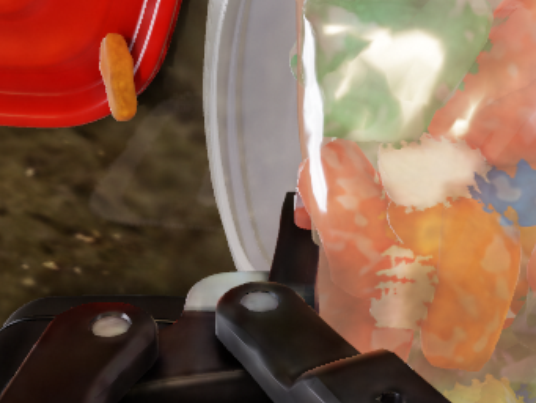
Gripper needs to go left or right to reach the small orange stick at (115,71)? left
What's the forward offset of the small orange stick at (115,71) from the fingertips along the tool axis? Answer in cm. 12.0
